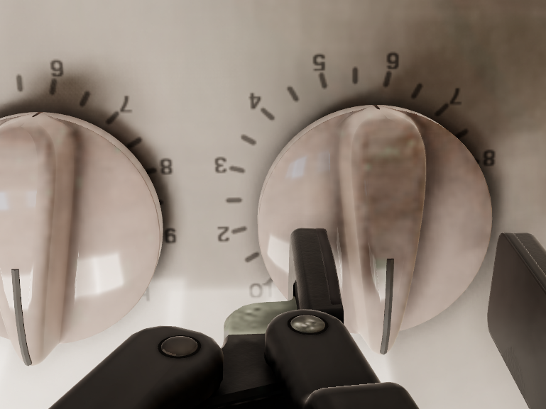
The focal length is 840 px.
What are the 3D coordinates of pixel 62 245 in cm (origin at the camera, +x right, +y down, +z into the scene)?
(-4.3, 0.8, 17.2)

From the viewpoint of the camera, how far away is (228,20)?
178 millimetres

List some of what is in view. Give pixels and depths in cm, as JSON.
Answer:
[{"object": "stove knob", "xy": [388, 200], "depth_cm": 16.2}]

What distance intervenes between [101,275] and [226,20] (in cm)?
6.1

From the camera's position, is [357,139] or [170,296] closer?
[357,139]

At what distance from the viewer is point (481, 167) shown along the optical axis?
18.8 cm

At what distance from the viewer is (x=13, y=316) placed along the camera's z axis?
0.166 metres

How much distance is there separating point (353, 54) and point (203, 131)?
0.120 feet

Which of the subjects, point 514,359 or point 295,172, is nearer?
point 514,359

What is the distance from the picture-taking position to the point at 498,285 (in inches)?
6.45

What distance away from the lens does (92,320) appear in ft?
0.610

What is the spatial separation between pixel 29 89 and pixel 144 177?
3.1cm

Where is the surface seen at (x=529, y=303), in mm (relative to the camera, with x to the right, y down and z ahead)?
(45, 17, 145)

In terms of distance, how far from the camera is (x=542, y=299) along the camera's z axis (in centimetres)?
13.9

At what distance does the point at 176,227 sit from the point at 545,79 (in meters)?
0.088

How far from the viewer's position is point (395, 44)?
7.09 inches

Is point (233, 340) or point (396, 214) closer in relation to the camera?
point (233, 340)

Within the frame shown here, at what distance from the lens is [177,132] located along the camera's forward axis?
0.184 meters
